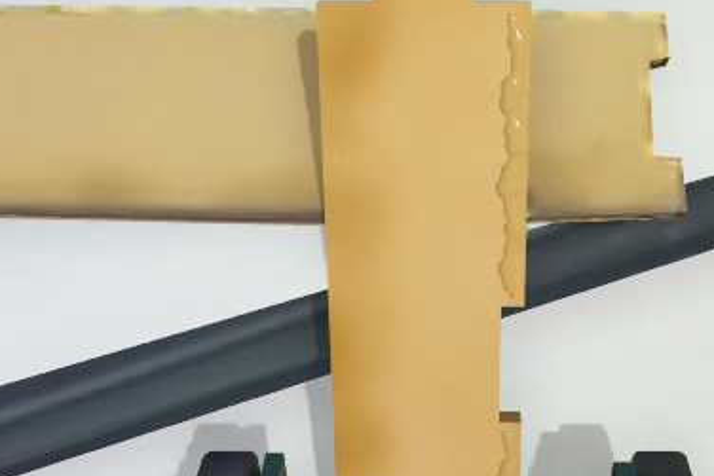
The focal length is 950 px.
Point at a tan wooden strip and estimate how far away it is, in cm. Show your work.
Position in the image: (420, 169)
Edge pixels: (328, 295), (523, 295)
Size in the image = 523 - 328 = 195 px
True size ≈ 2.1 cm
Distance = focal length × true size / size in the image = 950 × 2.1 / 195 = 10.2 cm
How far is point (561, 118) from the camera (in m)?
0.104
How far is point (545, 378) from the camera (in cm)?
12.7
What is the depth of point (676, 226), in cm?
11.7
